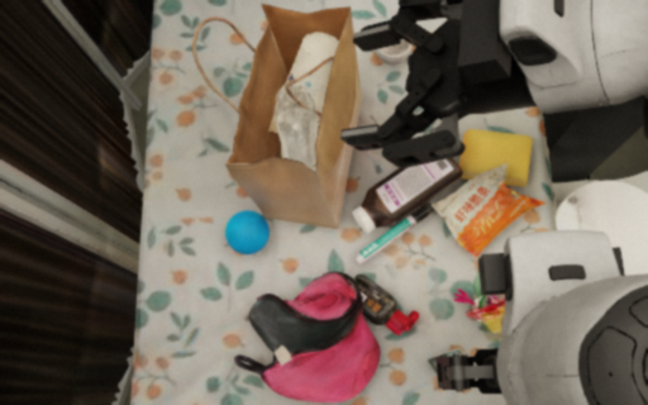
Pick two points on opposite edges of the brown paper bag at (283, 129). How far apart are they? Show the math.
Actual size ≈ 29.8 cm
Opposite edges: (268, 5), (295, 222)
Size in pixels = √((295 - 268)² + (222 - 5)²) = 219 px
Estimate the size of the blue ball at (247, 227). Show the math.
Actual size ≈ 6.1 cm
Opposite edges: (247, 210), (247, 254)
Size in pixels = 254 - 210 = 44 px
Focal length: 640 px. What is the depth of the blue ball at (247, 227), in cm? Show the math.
Distance = focal length × actual size / size in pixels = 640 × 6.1 / 44 = 88.7 cm
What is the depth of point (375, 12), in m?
1.008
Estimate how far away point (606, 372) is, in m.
0.247
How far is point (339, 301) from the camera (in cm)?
84.5
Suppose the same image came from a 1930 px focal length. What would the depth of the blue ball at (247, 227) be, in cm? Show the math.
Distance = focal length × actual size / size in pixels = 1930 × 6.1 / 44 = 267.6 cm
